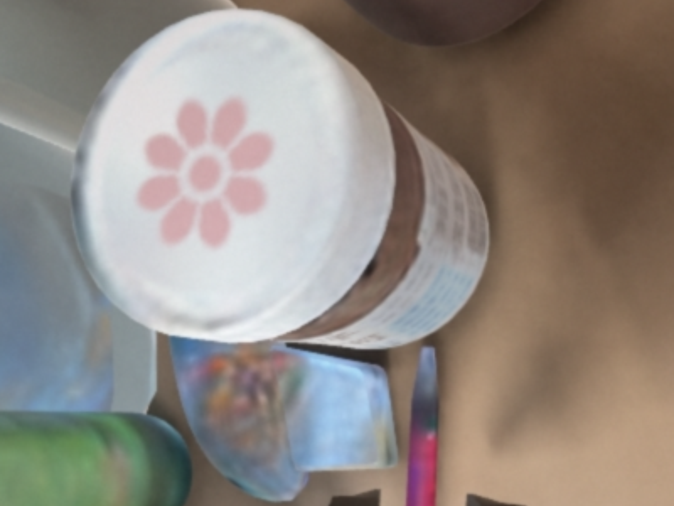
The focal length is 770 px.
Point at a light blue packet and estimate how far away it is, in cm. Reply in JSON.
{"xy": [320, 403], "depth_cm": 26.7}
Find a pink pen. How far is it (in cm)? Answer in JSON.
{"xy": [422, 501], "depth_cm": 25.3}
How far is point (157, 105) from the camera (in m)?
0.191
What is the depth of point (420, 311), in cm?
22.7
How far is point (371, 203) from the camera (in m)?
0.168
